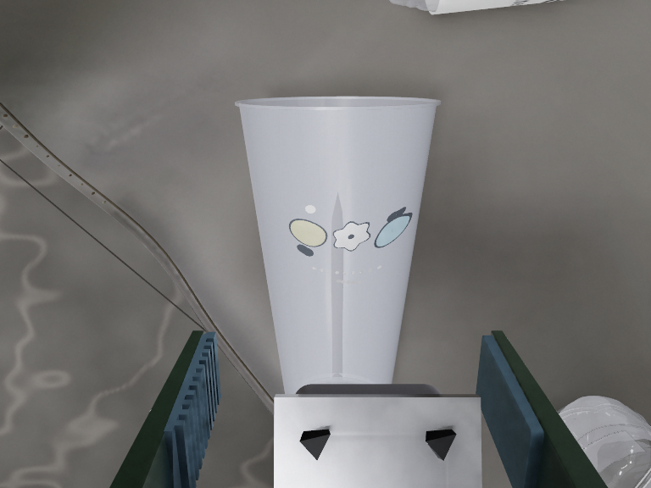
Input: What's the camera depth reading for the frosted plastic cup seen at (356,159)?
Options: 4.3 cm | 7.3 cm | 12.3 cm | 20.8 cm
Output: 20.8 cm
Input: Please check if the fingers are aligned to the spot at pixel (303,235) within 5 cm.
Options: Yes | No
Output: Yes
Input: What is the depth gap between the gripper fingertips and the spot at pixel (362,223), along the approach direction only?
Options: 3.7 cm | 10.1 cm | 7.2 cm | 5.2 cm
Output: 5.2 cm
Input: In which lateral direction, left or right, does the spot at pixel (402,223) sit relative to the gripper?
Options: right | left
Output: right
Input: If I wanted my jaws lined up with the frosted plastic cup seen at (356,159), how far would I slide sideways? (Unit: centimetres)
Output: right: 0.4 cm
Input: In the gripper's camera frame: up or down to point at the frosted plastic cup seen at (356,159)?
Options: up | down
Output: up
